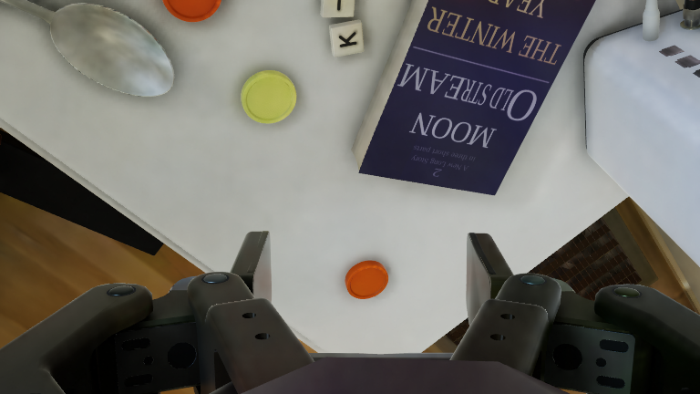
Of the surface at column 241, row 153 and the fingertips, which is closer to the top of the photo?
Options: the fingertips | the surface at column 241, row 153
the surface at column 241, row 153
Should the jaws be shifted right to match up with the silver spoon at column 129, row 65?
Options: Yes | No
No
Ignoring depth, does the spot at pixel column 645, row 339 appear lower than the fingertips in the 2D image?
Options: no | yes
yes
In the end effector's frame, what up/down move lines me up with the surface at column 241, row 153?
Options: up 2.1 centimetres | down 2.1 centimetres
down 2.1 centimetres
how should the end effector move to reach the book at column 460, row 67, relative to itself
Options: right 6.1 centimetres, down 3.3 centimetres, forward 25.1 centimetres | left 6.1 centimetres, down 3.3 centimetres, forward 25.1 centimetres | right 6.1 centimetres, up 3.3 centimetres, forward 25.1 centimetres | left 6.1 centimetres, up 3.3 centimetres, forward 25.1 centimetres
right 6.1 centimetres, up 3.3 centimetres, forward 25.1 centimetres
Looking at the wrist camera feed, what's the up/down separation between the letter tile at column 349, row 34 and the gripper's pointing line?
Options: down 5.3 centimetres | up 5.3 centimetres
up 5.3 centimetres
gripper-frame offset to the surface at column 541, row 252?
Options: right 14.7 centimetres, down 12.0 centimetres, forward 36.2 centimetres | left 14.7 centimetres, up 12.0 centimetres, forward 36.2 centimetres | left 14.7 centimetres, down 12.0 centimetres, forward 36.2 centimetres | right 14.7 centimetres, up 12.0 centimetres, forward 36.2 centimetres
right 14.7 centimetres, down 12.0 centimetres, forward 36.2 centimetres
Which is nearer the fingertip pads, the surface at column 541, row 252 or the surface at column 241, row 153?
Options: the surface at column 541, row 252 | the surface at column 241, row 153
the surface at column 241, row 153
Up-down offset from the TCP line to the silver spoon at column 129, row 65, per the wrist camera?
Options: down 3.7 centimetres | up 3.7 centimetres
up 3.7 centimetres
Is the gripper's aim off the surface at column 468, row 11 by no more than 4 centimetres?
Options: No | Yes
No
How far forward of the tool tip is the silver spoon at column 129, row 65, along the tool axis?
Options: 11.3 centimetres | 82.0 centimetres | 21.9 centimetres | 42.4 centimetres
21.9 centimetres
